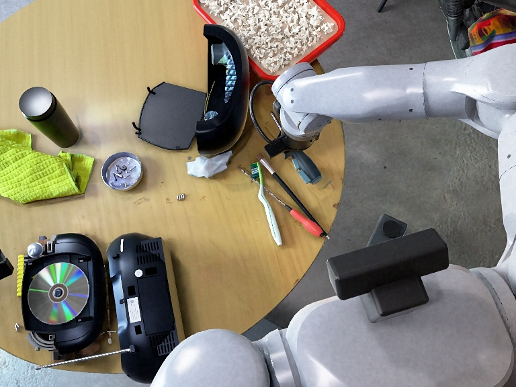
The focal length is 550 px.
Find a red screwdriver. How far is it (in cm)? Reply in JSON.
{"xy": [314, 229], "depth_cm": 113.5}
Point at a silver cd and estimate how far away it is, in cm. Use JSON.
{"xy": [48, 282], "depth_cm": 107.9}
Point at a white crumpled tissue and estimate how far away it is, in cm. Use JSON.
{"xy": [202, 162], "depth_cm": 120.3}
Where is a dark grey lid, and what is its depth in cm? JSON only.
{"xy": [166, 113], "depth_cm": 125.4}
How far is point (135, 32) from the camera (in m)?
1.337
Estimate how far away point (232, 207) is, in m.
1.182
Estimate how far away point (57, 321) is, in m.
1.053
